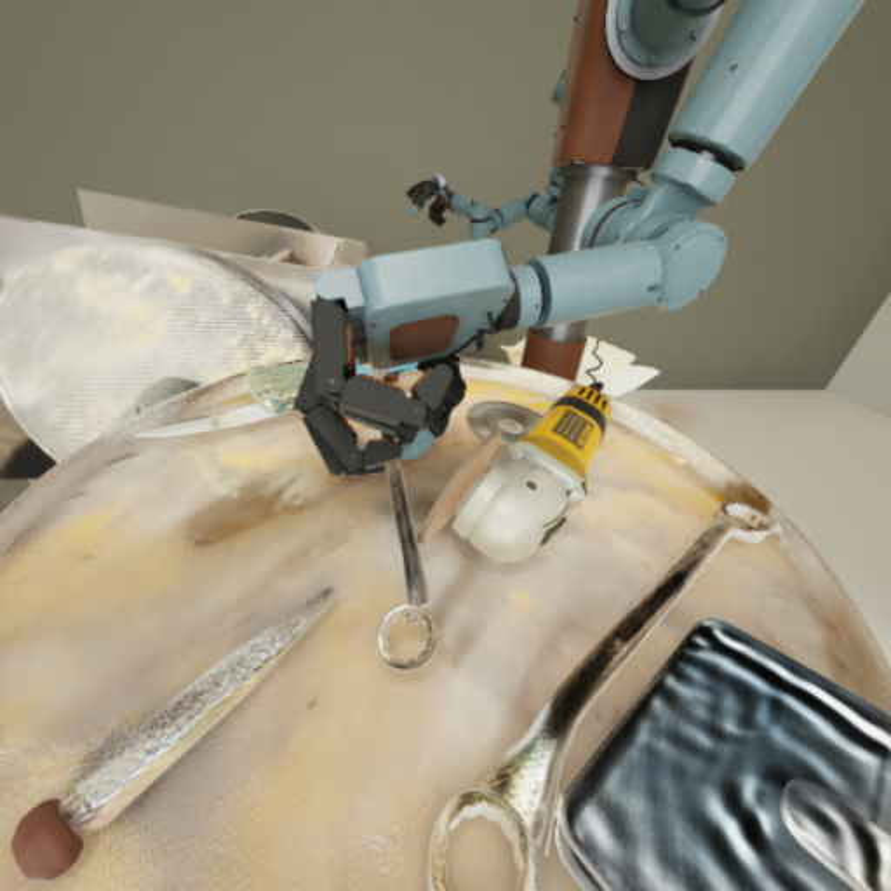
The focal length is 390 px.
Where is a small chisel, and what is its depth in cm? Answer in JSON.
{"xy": [101, 796], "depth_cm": 14.9}
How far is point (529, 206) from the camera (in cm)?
122.2
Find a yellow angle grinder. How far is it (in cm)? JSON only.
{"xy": [550, 496], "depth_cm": 26.4}
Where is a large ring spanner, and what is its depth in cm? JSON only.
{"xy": [524, 799], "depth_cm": 16.2}
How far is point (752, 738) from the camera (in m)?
0.177
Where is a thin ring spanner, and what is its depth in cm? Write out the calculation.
Position in the image: (404, 519)
Opposite edges: (407, 496), (407, 671)
Apparent size = 671 - 496 = 175 px
Physical size: about 10.9 cm
Distance = focal length * physical size / apparent size = 390 * 10.9 / 175 = 24.3 cm
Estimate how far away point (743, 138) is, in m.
0.261
